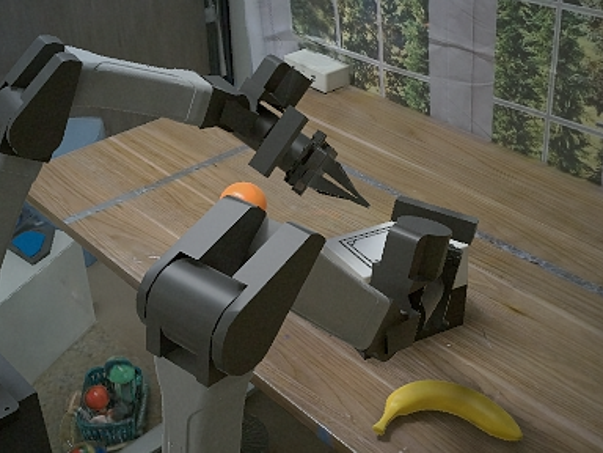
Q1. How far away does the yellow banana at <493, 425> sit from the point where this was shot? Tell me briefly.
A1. Approximately 103 centimetres.

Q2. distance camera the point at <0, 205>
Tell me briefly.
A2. 101 centimetres, roughly.

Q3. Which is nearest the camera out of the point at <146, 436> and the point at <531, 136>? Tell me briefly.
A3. The point at <531, 136>, it seems.

